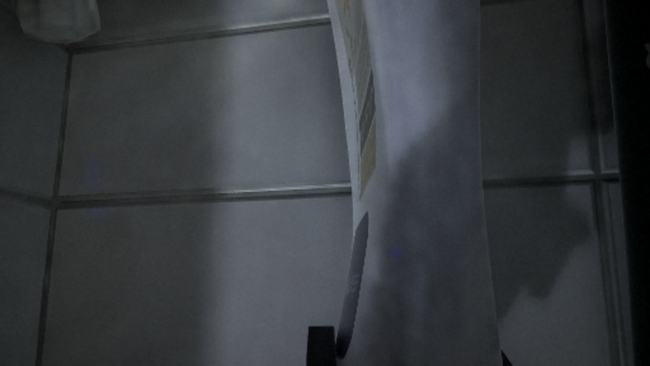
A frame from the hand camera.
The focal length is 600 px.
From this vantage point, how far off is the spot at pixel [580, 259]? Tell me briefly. It's about 21.0 cm away.
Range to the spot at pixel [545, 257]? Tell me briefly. The spot at pixel [545, 257] sits about 21.3 cm away.
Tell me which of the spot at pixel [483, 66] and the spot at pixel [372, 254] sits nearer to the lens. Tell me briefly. The spot at pixel [372, 254], I think.
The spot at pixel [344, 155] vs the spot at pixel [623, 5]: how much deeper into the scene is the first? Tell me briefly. Depth difference is 5.1 cm.
